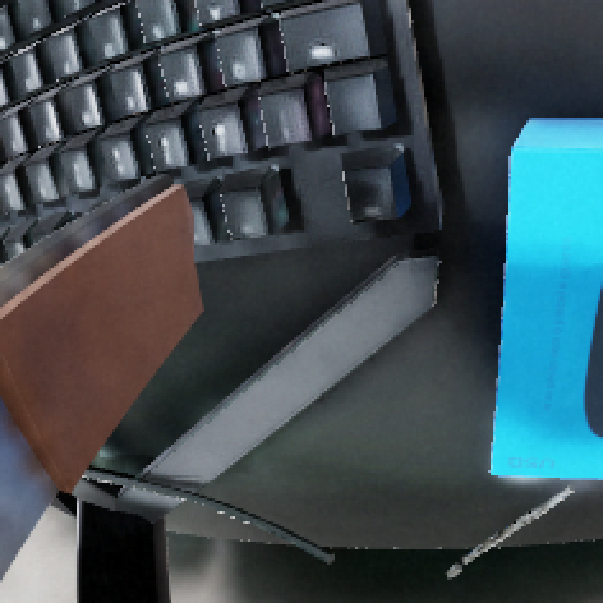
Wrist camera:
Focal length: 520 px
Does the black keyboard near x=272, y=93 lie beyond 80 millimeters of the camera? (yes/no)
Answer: yes
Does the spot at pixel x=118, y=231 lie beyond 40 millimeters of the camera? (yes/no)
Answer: yes
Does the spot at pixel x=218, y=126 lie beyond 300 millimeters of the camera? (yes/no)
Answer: no
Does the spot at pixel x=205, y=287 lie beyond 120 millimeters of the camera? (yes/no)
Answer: yes
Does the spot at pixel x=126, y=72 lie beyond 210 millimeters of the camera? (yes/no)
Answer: no
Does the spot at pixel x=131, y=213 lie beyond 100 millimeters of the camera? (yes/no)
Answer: no
